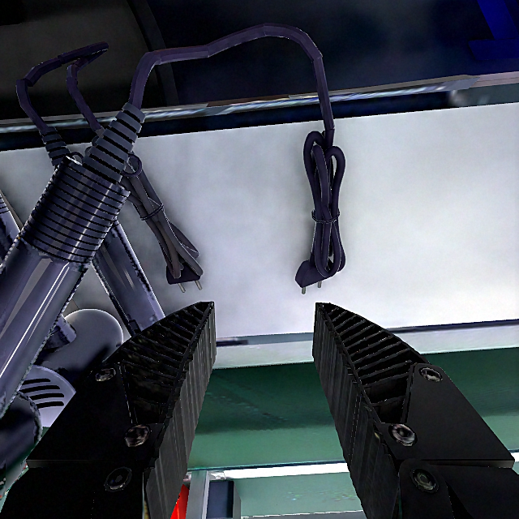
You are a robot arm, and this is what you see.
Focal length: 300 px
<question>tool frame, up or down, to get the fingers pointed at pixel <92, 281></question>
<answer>Down</answer>
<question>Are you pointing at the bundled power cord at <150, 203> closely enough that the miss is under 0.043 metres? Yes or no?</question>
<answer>No</answer>
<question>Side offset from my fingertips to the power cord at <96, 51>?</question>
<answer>0.146 metres left</answer>
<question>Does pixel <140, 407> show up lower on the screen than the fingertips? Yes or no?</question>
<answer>Yes</answer>
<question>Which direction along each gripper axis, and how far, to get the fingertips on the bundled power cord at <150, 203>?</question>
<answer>0.090 metres left / 0.037 metres up / 0.127 metres forward</answer>
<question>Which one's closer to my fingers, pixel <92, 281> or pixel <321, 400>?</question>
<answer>Pixel <92, 281></answer>
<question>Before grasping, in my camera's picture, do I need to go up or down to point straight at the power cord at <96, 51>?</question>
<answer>Up</answer>
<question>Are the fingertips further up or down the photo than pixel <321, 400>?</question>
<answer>Up</answer>
